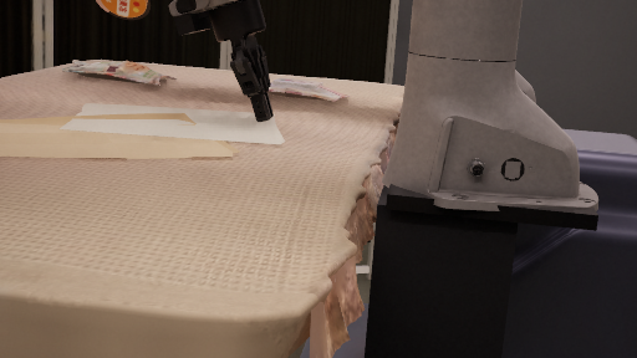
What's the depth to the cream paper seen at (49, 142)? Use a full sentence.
From the lens, the cream paper seen at (49, 142) is about 106 cm away.
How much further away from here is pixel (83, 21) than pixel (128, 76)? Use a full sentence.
The depth offset of pixel (83, 21) relative to pixel (128, 76) is 57 cm.
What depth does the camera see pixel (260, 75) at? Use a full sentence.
Pixel (260, 75) sits 128 cm from the camera.
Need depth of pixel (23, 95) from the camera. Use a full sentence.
From where the picture was taken, pixel (23, 95) is about 142 cm away.
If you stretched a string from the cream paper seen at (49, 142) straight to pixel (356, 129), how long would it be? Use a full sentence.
The estimated distance from pixel (356, 129) to the cream paper seen at (49, 142) is 45 cm.
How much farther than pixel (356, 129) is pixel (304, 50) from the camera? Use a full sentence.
The additional distance from the camera to pixel (304, 50), beyond pixel (356, 129), is 131 cm.
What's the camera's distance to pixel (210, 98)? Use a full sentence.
The scene depth at pixel (210, 98) is 152 cm.
